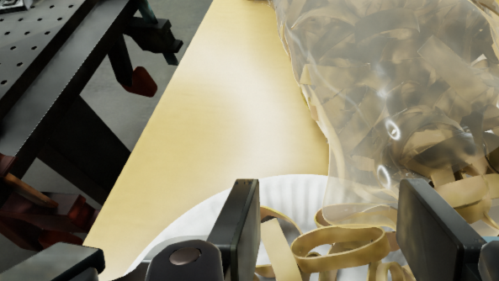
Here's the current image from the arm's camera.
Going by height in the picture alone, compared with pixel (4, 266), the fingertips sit higher.
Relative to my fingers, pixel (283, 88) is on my left.
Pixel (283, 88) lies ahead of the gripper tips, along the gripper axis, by 0.20 meters.
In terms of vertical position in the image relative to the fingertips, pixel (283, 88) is further up.
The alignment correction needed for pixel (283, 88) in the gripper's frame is 0.02 meters left and 0.02 meters up.
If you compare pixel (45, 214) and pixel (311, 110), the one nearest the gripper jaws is pixel (311, 110).
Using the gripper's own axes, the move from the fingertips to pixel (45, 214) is 0.23 meters left, 0.09 meters down and 0.16 meters forward.
